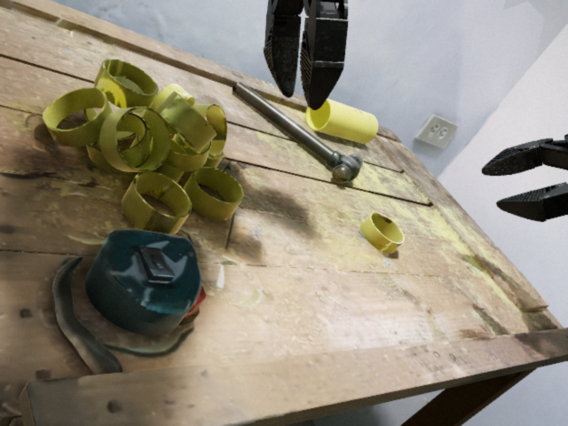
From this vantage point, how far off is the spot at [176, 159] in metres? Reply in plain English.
Somewhere near 0.461 m.
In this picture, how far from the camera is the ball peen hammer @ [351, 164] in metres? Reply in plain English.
Approximately 0.720 m.
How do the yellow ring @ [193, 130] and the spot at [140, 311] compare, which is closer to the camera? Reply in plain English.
Going with the spot at [140, 311].
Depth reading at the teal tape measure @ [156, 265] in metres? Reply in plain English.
Estimated at 0.338 m.
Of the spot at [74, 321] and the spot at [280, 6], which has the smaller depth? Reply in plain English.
The spot at [74, 321] is closer to the camera.
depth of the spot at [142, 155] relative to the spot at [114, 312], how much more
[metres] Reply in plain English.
0.116 m.
